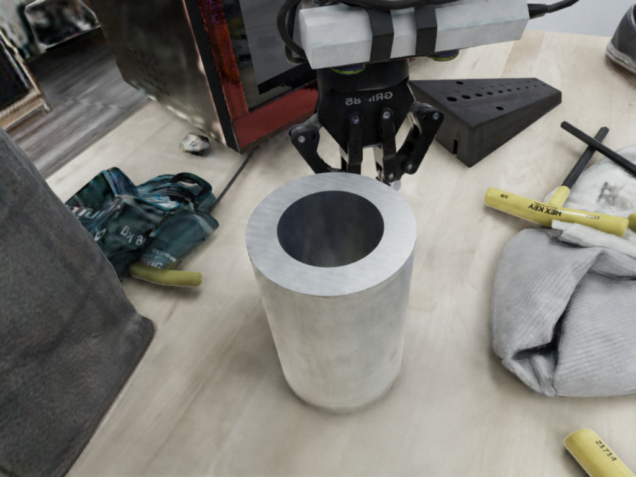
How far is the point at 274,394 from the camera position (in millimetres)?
351

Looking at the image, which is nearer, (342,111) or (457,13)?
(457,13)

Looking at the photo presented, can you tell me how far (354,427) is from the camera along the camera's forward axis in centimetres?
32.9

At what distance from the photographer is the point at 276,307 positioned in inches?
10.08

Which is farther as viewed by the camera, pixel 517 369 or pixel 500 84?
pixel 500 84

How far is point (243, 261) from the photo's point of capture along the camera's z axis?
450 millimetres

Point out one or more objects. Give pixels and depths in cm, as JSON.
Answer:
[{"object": "grey hollow cylinder", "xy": [310, 279], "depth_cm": 23.3}, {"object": "black wedge block", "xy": [467, 111], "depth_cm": 52.3}, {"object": "large hex key", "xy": [599, 148], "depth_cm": 49.2}]

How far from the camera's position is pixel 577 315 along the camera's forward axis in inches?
13.24

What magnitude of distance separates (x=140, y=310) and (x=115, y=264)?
55mm

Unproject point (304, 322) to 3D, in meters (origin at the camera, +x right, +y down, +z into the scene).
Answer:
(-0.008, 0.048, 0.249)

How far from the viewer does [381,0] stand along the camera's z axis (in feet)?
0.786

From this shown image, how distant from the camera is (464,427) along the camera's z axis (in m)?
0.323

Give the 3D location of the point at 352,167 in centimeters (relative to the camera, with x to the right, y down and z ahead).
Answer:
(3.0, -6.1, 37.8)

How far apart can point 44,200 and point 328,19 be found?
213 millimetres

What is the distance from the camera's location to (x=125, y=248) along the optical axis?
0.429m

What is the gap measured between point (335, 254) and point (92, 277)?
180 mm

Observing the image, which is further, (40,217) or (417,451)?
(417,451)

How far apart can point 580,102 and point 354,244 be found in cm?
47.6
